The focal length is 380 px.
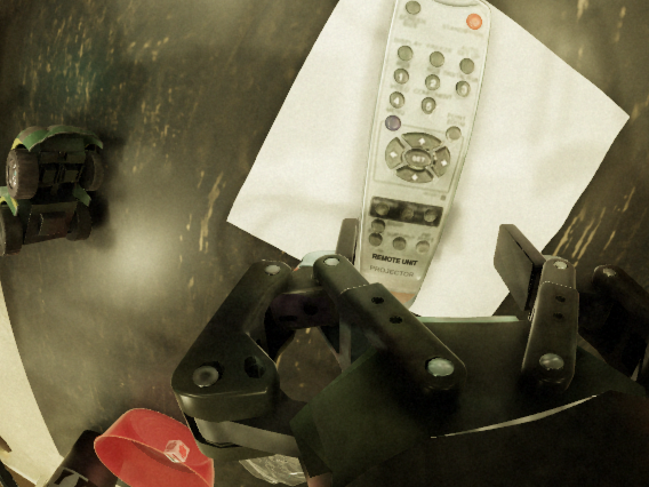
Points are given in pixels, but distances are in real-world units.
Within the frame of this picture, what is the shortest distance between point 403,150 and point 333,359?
14.9 cm

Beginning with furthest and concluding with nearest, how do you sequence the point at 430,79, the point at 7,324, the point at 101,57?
the point at 7,324 → the point at 101,57 → the point at 430,79

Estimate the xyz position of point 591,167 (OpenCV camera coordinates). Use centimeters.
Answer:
(14.7, -4.0, 17.1)

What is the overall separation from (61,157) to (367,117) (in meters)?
0.168

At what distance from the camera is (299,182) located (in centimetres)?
19.2

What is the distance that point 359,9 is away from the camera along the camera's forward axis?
0.499ft

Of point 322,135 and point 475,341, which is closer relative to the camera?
point 475,341

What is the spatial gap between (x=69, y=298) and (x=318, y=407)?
10.70 inches

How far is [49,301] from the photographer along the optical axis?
260 mm

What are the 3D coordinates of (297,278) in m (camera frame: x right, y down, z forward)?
(-0.009, 0.011, 0.123)

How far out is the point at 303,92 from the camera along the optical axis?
0.565 feet

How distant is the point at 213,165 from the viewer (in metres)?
0.196

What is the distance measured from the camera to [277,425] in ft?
0.248

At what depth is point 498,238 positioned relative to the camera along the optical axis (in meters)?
0.157

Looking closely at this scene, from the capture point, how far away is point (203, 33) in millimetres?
165

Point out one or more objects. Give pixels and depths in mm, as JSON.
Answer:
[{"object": "toy car", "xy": [33, 177], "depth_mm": 151}, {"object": "red bowl", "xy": [143, 449], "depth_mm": 327}, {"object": "silver remote", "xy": [402, 126], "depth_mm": 159}]

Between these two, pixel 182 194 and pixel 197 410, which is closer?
pixel 197 410

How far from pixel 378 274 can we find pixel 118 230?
0.539 ft
